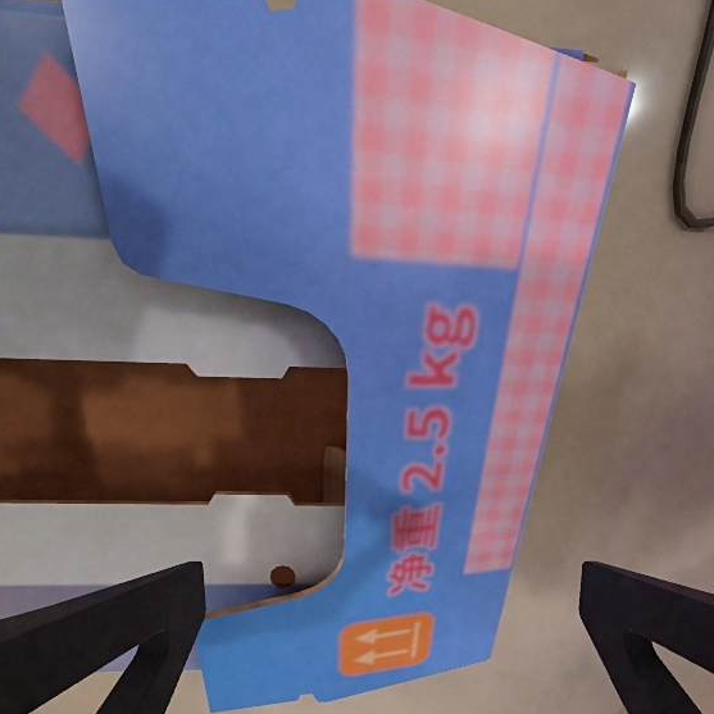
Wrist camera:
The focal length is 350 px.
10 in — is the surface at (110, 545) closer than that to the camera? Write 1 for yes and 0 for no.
1
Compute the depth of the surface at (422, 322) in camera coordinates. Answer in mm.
107 mm.
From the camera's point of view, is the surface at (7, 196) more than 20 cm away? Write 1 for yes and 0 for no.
0
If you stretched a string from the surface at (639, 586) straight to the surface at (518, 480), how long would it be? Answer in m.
0.072 m.
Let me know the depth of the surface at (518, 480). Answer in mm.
128 mm.
